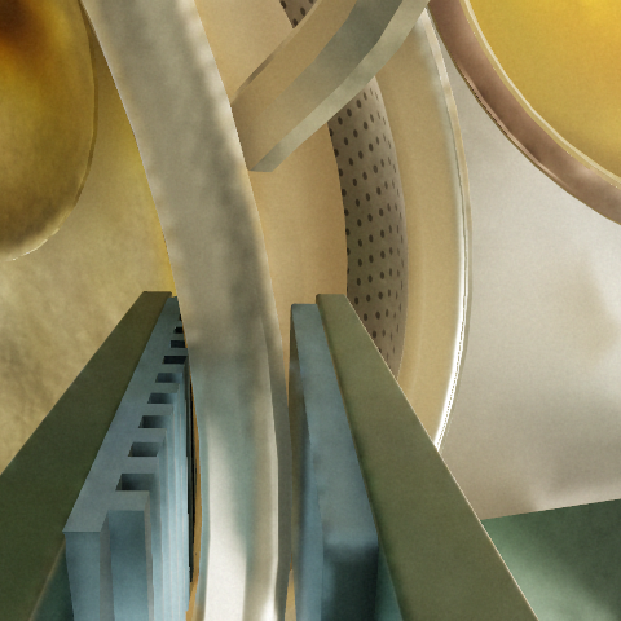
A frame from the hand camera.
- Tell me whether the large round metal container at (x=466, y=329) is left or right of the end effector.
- right
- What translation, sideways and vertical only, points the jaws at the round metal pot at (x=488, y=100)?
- right 1.9 in / up 1.3 in
